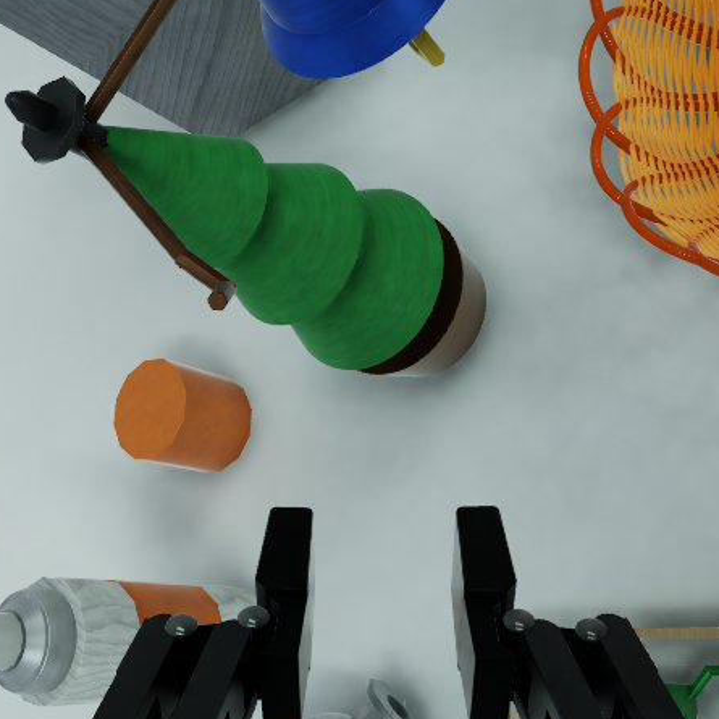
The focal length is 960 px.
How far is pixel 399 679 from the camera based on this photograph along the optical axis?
345 millimetres

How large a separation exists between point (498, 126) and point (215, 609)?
0.215 meters

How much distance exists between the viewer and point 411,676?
343mm

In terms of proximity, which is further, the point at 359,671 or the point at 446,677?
the point at 359,671

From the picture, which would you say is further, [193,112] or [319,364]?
[193,112]

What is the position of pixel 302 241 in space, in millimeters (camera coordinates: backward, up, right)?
(-284, 34, -17)

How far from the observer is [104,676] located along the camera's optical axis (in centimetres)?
31.7

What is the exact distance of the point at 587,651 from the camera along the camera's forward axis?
13.5 centimetres

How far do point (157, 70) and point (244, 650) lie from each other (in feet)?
1.074

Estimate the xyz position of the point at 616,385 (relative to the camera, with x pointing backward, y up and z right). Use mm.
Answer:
(-323, -9, 87)

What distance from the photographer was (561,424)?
1.088 ft

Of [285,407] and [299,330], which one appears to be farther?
[285,407]

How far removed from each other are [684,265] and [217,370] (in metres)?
0.210

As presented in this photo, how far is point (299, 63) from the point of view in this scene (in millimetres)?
168

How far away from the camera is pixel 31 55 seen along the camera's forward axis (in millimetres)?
584

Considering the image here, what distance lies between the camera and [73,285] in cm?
51.2

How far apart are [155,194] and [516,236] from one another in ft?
0.502

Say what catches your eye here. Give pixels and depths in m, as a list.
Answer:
- orange lid (201, 435): 0.393 m
- hook (685, 692): 0.272 m
- tree (259, 235): 0.278 m
